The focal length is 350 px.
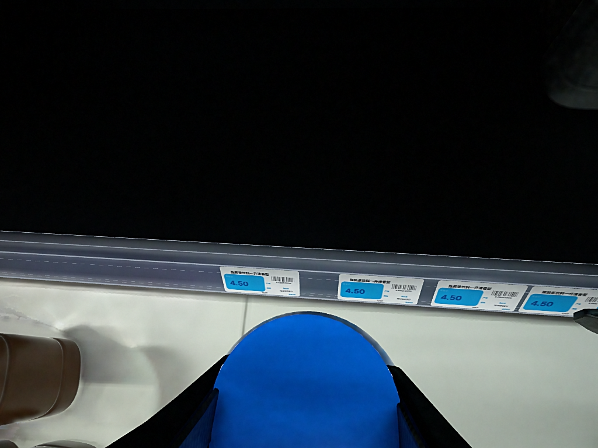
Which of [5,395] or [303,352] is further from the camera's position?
[5,395]

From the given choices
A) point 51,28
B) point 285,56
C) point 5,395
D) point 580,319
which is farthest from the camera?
point 51,28

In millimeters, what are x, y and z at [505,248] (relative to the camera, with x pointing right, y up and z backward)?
(205, -25, -351)

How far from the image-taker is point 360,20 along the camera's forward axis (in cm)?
48.0

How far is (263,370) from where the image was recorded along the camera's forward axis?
78 millimetres

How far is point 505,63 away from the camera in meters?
0.44

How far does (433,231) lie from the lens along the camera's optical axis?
0.36 metres

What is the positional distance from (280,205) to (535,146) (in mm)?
290

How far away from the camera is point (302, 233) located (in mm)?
372

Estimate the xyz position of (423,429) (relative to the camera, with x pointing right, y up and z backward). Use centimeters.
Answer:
(2.3, -3.8, -6.5)

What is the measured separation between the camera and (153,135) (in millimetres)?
434

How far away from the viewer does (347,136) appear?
413 millimetres

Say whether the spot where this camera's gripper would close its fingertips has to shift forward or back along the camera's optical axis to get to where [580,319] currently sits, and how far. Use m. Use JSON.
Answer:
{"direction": "forward", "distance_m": 0.088}

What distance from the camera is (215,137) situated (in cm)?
42.6

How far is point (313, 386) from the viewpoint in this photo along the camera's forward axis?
7.6 cm

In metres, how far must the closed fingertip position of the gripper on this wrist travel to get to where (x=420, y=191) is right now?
0.32

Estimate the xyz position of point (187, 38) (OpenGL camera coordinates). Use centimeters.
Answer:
(-15.5, 25.9, -49.1)

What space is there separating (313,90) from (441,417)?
16.74 inches

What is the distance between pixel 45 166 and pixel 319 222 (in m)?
0.34

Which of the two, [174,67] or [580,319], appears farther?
[174,67]

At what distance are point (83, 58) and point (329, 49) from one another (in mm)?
342

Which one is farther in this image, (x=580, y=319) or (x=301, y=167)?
(x=301, y=167)

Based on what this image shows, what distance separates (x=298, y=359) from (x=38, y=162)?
0.48m

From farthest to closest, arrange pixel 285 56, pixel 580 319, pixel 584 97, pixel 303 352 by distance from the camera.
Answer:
pixel 285 56
pixel 584 97
pixel 580 319
pixel 303 352

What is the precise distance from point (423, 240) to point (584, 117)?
0.800 feet

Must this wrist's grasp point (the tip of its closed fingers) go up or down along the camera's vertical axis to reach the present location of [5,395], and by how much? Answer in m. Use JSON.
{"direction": "down", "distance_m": 0.119}

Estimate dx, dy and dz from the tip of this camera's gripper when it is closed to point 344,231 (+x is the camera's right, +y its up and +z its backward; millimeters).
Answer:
(46, 35, -274)
